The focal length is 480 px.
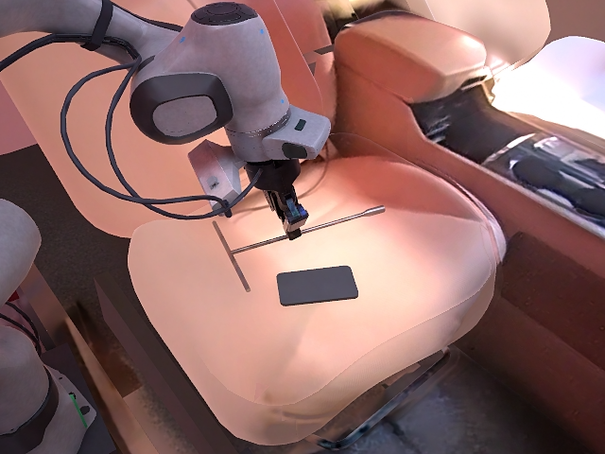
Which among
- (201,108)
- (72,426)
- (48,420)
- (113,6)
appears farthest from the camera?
(72,426)

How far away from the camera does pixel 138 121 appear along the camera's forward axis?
0.539m

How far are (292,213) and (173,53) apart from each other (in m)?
0.255

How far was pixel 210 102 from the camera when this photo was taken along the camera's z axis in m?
0.528

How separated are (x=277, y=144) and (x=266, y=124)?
0.028 m

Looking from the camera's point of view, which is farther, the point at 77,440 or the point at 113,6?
the point at 77,440

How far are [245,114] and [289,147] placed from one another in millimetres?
66

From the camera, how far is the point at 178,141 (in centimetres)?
55.3

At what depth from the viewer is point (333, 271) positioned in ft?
2.506

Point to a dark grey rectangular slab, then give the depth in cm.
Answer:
[298, 282], 75.0 cm

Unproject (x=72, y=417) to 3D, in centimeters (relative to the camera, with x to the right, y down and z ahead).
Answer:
(-32.8, 27.1, 68.4)

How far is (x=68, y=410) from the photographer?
2.211 ft

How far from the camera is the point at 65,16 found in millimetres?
543

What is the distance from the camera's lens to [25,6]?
48.0 cm

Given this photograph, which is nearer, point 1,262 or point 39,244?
point 1,262

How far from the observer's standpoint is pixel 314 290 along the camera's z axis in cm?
73.6

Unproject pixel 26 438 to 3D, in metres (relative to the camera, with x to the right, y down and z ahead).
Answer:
(-0.346, 0.265, 0.602)

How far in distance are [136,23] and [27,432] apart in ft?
1.719
